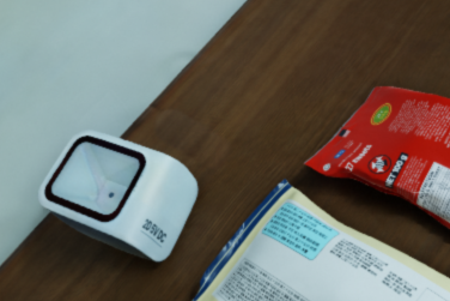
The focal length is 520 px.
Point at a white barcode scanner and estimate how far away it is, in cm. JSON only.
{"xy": [98, 185], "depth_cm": 52.3}
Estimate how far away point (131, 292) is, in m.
0.48
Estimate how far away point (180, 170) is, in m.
0.49
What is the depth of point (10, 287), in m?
0.55
